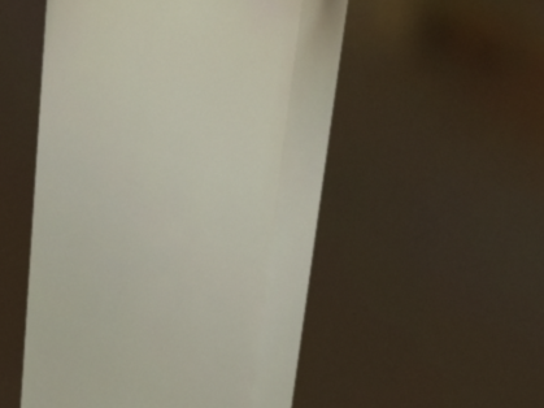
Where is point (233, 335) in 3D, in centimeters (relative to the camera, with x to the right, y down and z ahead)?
(-0.6, 2.0, 41.5)

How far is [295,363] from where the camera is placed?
0.432 m

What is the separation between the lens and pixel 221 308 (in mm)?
414

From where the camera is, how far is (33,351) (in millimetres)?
434

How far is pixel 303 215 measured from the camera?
0.415 meters

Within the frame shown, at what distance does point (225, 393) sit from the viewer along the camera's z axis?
419 millimetres

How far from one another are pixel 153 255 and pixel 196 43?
0.118 feet

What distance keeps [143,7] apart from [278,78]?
0.023m

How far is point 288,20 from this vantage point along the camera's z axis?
392 mm

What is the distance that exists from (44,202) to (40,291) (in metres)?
0.015

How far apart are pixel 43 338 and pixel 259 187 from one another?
50mm

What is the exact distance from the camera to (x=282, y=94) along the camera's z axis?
39.6cm

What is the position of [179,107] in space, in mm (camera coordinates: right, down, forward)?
(-14, -14, 405)

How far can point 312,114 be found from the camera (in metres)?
0.407

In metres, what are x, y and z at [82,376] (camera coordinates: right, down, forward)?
(-0.030, 0.027, 0.431)

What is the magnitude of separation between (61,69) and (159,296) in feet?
0.124

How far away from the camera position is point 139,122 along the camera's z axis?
1.343ft

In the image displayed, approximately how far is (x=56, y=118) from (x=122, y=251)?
0.074 ft
